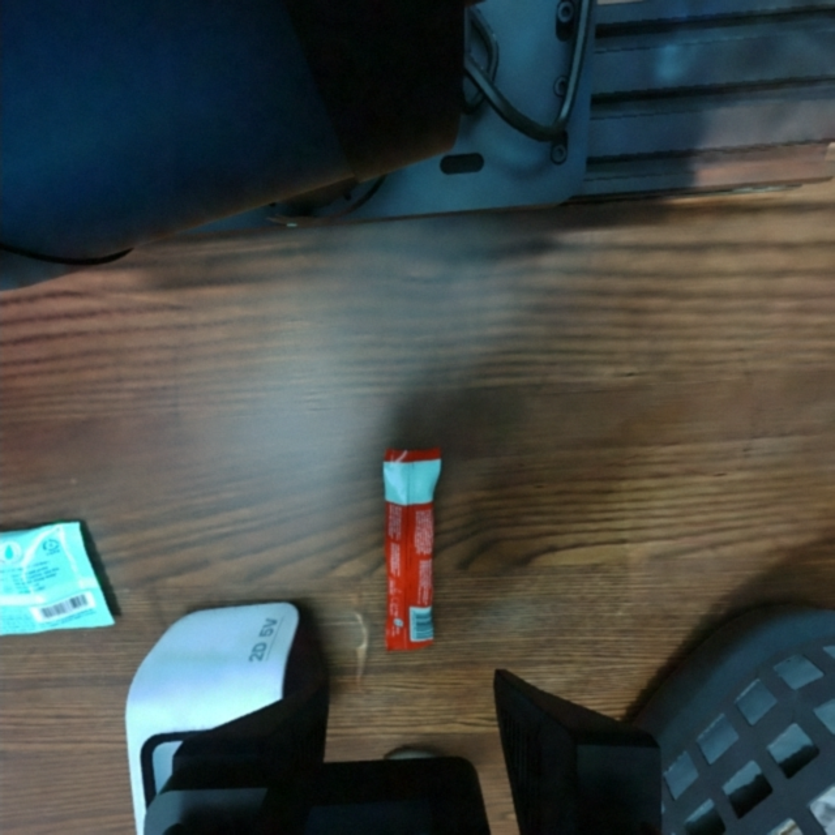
1. How far ahead of the fingertips, along the approach axis, is the point at (93, 509)?
2.5 inches
2. Say the move that gets the fingers lined up with the point at (784, 817).
right by 6.7 inches; down by 2.7 inches
3. gap between jaw tips and the point at (562, 590)?
5.1 inches
4. tcp to the point at (784, 817) along the approach axis, how far
0.7 inches
